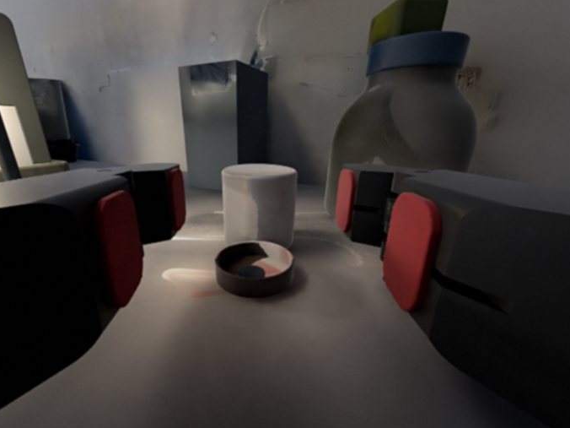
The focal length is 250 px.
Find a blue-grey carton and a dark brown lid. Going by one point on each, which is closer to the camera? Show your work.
Blue-grey carton: pixel (209, 100), depth ≈ 40.2 cm
Dark brown lid: pixel (260, 254), depth ≈ 22.3 cm
Depths: 22.3 < 40.2
Closer to the camera: dark brown lid
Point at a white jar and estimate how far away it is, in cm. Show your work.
Position in the image: (272, 192)
Opposite edges: (223, 203), (295, 207)
Span in pixels = √((295 - 223)² + (207 - 203)²) = 72 px
Physical span ≈ 6.4 cm
Depth = focal length × physical span / span in pixels = 250 × 6.4 / 72 = 22.2 cm
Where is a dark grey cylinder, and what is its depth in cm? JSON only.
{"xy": [2, 154], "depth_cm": 36.0}
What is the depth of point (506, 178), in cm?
36.4
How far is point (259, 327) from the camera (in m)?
0.147
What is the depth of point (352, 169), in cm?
13.8
